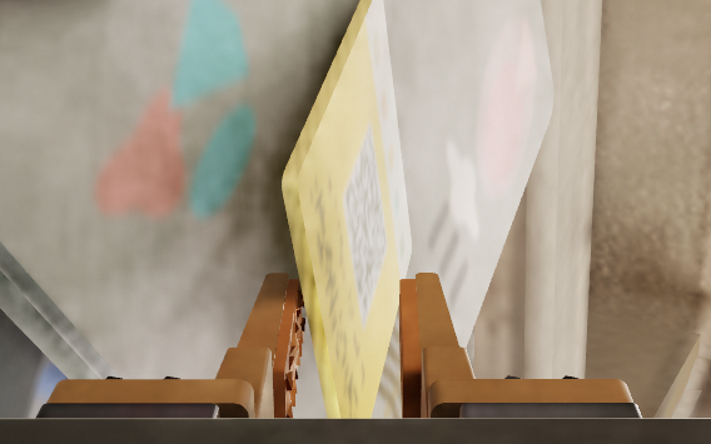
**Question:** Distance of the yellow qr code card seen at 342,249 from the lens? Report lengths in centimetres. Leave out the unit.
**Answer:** 21.5

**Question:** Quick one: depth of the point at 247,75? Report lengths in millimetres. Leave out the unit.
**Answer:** 212

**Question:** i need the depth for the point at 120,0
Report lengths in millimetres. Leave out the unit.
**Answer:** 175

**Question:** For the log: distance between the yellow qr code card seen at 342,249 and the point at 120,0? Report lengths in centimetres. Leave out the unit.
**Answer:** 6.7

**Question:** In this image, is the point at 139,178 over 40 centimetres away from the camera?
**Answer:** Nope

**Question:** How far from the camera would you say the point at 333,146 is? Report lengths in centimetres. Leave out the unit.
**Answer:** 20.8

